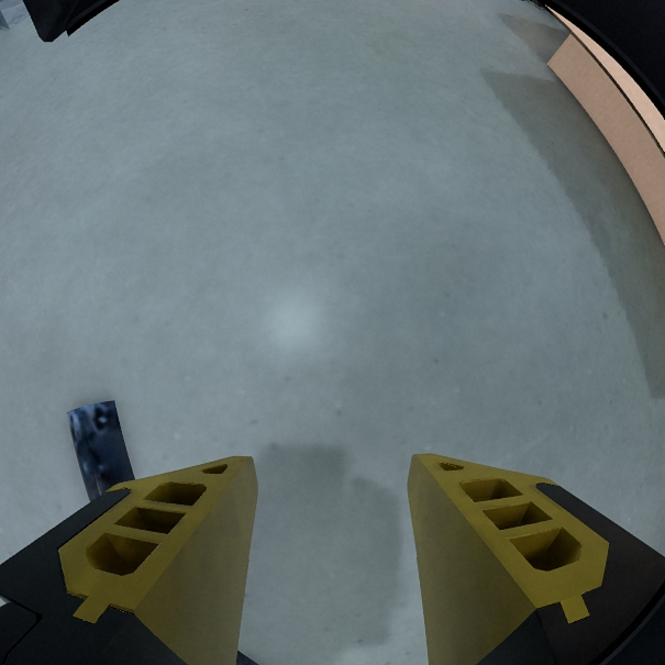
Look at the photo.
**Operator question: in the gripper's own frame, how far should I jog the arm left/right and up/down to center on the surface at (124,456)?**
Left: 10 centimetres, then down: 5 centimetres

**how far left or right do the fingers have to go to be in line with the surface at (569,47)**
Right: 25 centimetres

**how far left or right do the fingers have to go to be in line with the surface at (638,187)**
Right: 31 centimetres

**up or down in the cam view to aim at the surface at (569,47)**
Up

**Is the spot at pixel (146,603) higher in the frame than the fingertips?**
No

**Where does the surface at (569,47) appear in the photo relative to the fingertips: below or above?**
Above

